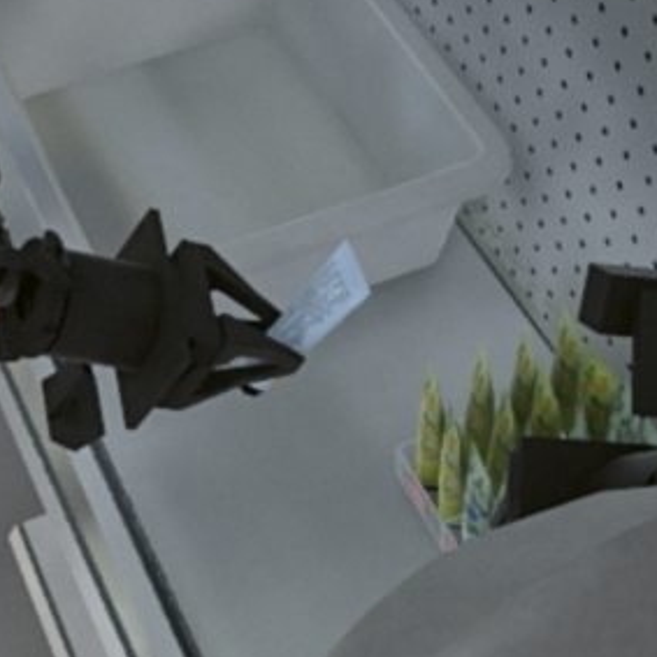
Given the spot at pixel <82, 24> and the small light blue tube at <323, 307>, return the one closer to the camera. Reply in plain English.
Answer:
In the depth comparison of the spot at pixel <82, 24> and the small light blue tube at <323, 307>, the closer one is the small light blue tube at <323, 307>.
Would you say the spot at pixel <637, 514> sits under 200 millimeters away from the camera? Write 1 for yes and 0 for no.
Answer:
0
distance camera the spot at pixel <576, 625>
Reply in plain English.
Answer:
From where the picture was taken, the spot at pixel <576, 625> is about 336 millimeters away.
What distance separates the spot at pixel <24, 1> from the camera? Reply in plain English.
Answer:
The camera depth at the spot at pixel <24, 1> is 1187 millimeters.
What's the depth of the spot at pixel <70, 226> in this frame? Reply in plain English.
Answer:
The camera sees the spot at pixel <70, 226> at a depth of 963 millimeters.
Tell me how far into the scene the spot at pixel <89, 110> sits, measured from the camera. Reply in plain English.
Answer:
Along the camera's viewing axis, the spot at pixel <89, 110> is 1223 millimeters out.
